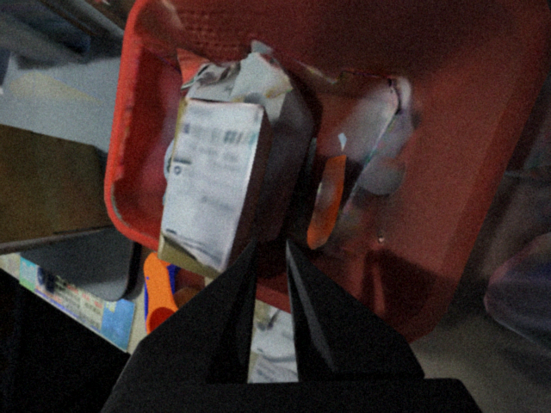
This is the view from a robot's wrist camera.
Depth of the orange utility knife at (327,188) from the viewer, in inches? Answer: 9.4 in.
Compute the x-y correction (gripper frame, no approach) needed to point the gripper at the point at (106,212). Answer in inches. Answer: Left 11.6 in and down 3.6 in.
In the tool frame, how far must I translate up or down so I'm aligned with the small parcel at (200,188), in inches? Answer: Up 0.7 in.
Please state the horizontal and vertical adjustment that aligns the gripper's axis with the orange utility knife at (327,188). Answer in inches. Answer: Right 2.9 in and down 0.8 in.
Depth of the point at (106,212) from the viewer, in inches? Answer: 12.8 in.
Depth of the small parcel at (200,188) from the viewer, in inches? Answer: 5.8 in.
